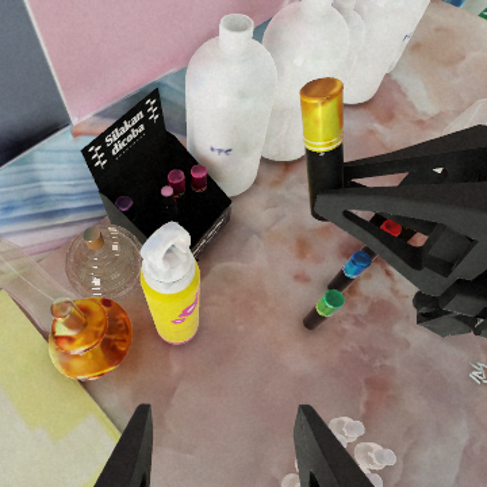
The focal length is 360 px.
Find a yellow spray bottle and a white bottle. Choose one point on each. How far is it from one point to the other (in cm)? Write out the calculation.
Yellow spray bottle: pixel (181, 306), depth ~ 28.4 cm
White bottle: pixel (214, 141), depth ~ 39.5 cm
Offset across the image ~ 16.5 cm
Depth offset = 39.5 - 28.4 = 11.1 cm
Total distance = sqrt(offset across the image**2 + depth offset**2) = sqrt(16.5**2 + 11.1**2) = 19.9 cm
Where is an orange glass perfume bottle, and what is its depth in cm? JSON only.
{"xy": [75, 348], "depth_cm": 30.3}
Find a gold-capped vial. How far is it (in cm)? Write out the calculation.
Pixel: (323, 140)
Edges: (304, 149), (343, 149)
Size in the image = 343 - 304 = 39 px
Real size ~ 1.9 cm
Depth = focal length * real size / size in the image = 360 * 1.9 / 39 = 17.5 cm
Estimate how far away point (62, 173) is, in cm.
37.0
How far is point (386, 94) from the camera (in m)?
0.589
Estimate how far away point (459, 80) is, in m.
0.607
